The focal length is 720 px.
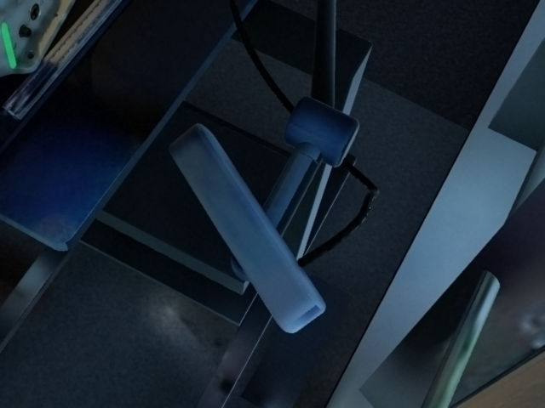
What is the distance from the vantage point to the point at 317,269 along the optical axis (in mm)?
2051

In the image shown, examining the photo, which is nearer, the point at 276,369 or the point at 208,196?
the point at 208,196

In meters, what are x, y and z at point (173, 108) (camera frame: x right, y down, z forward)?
(-0.141, -0.137, 1.024)

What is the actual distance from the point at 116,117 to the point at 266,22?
0.982 feet

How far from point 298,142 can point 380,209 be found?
5.011 ft

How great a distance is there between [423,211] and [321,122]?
1575mm

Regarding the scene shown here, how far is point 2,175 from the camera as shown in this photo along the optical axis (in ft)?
3.079

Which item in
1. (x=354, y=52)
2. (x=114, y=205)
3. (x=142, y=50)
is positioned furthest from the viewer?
(x=114, y=205)

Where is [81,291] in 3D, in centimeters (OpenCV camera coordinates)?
(-52.1, 24.0, 195.7)

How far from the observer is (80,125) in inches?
38.74

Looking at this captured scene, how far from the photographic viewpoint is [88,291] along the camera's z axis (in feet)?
6.429

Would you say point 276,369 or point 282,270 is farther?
point 276,369

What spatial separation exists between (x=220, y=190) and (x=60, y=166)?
0.493 m

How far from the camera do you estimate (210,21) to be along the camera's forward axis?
1088mm

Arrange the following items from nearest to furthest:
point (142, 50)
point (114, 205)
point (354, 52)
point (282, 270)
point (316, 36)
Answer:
1. point (282, 270)
2. point (316, 36)
3. point (142, 50)
4. point (354, 52)
5. point (114, 205)

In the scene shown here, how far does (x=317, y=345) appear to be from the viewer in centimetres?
194.7

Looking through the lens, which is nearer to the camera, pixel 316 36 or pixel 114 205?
pixel 316 36

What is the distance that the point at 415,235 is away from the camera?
2.129 meters

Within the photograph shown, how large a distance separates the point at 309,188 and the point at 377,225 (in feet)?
2.442

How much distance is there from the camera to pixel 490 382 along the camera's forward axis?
1.310 m

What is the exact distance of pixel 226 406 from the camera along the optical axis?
185.4 cm

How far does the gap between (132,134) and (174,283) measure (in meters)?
0.919

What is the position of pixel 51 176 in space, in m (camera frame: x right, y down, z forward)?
(-0.290, -0.036, 0.944)
